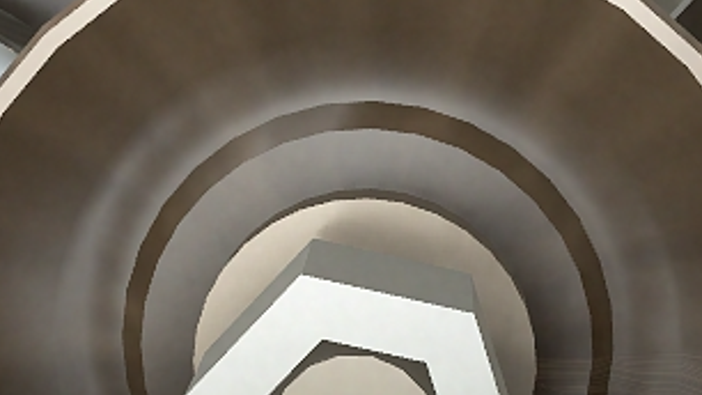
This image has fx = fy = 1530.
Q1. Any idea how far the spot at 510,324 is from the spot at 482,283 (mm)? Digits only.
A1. 4

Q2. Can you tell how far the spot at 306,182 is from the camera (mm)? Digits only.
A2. 126

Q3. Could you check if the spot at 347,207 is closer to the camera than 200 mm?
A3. Yes.

